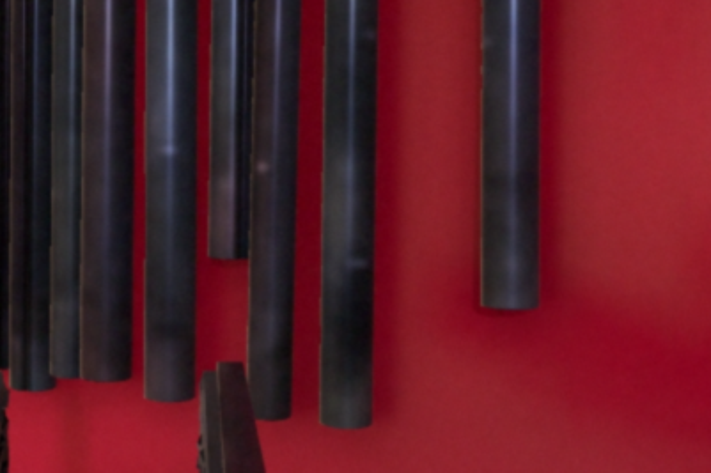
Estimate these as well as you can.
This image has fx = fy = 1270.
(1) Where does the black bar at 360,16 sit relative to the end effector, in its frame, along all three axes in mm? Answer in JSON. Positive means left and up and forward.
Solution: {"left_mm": -49, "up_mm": 45, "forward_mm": 82}
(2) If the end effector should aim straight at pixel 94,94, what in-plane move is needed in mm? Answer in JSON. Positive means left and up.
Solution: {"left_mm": 7, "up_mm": 21}
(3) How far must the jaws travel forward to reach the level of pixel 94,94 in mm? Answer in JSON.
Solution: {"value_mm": 107}
